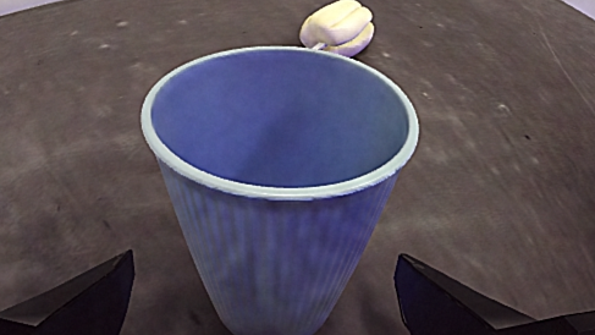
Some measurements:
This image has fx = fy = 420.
[request] Which of the two, the blue cup at (328, 125) or the cup brush at (326, 34), is further from the camera? Tell me briefly.
[reply] Looks like the cup brush.
[request] Edge to edge, how wide is the blue cup at (328, 125)? Tell me briefly.
[reply] 74 mm or so.
